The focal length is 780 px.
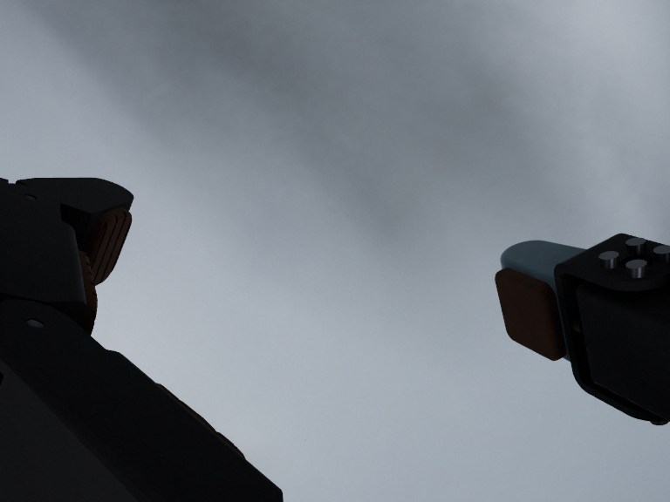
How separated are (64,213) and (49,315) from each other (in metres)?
0.047

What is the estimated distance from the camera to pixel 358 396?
15.78 inches

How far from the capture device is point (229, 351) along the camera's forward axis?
0.393 metres

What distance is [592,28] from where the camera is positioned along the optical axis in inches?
11.87

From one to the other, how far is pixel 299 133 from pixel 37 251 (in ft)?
0.707

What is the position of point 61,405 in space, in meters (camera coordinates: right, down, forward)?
(-0.032, 0.018, 0.091)

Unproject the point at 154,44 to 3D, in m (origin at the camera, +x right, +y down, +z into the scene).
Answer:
(-0.074, -0.085, 0.317)

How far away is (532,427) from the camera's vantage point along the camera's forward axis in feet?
1.321

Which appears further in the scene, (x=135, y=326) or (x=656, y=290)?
(x=135, y=326)

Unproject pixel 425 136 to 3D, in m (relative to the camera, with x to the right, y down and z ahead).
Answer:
(0.038, -0.049, 0.328)

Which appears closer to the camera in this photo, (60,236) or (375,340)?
(60,236)

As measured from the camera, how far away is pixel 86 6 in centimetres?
31.2

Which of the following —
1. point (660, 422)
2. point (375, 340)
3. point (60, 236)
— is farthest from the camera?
point (375, 340)

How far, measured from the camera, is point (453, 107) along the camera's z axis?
32.1cm

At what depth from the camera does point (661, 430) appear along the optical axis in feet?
1.303

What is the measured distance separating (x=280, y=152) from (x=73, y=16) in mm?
100

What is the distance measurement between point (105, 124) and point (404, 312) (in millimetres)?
162

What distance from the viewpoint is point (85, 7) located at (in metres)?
0.312

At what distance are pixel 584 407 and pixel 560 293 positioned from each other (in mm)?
255

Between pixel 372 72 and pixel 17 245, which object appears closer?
pixel 17 245

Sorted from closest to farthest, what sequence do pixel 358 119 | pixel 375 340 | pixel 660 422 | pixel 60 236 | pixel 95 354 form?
1. pixel 95 354
2. pixel 60 236
3. pixel 660 422
4. pixel 358 119
5. pixel 375 340

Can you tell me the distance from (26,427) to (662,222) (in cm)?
30.8

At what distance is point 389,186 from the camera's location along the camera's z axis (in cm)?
34.1
